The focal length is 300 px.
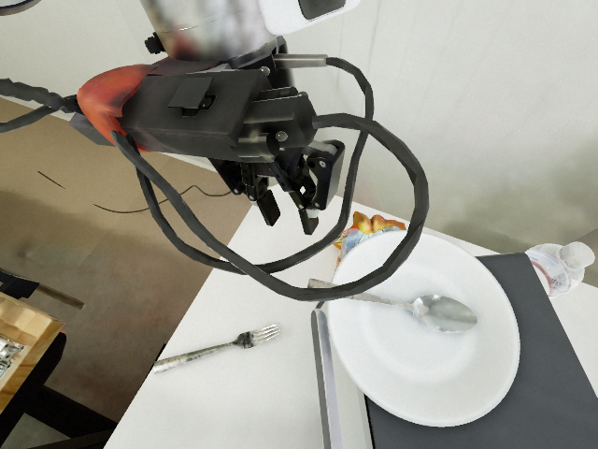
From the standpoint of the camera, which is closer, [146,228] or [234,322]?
[234,322]

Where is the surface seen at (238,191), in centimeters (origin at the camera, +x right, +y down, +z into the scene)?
(-6.2, -3.4, 31.1)

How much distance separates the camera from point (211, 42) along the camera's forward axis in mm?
170

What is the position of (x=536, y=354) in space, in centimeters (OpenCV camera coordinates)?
(22.2, 12.1, 28.1)

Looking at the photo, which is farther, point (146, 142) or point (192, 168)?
point (192, 168)

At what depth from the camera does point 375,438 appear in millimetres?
253

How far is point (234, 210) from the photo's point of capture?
1.486m

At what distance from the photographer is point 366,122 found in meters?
0.114

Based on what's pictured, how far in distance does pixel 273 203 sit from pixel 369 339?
16.8 cm

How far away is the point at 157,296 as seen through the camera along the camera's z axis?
1284mm

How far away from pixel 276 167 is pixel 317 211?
2.40 inches

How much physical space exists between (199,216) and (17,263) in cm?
83.3

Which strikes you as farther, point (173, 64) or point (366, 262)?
point (366, 262)

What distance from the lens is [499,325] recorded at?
27.8cm

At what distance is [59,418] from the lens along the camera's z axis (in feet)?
3.251

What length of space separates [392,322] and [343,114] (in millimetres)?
236

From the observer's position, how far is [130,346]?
46.86 inches

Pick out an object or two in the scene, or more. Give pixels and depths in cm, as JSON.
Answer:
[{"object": "silver fork", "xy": [165, 365], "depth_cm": 46.7}, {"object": "silver utensil", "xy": [455, 320], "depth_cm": 28.6}]
